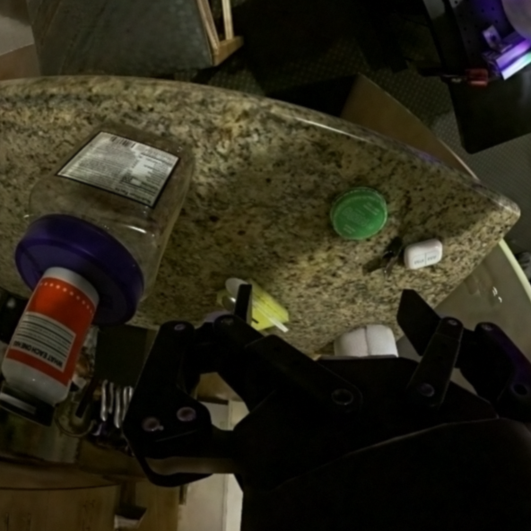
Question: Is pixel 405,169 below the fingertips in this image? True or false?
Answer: False.

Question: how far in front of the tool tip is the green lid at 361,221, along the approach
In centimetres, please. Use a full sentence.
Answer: The axial distance from the jaws to the green lid at 361,221 is 18.4 cm.

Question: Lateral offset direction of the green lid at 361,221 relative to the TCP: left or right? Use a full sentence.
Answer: The green lid at 361,221 is positioned to the gripper's right.

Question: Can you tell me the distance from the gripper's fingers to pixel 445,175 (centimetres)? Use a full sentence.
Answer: Distance from the claw tips to pixel 445,175 is estimated at 25.6 cm.

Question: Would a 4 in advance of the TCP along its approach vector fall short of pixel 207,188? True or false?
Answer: True

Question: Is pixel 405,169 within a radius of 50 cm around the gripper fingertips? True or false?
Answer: True

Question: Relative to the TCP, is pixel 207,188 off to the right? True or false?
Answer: False

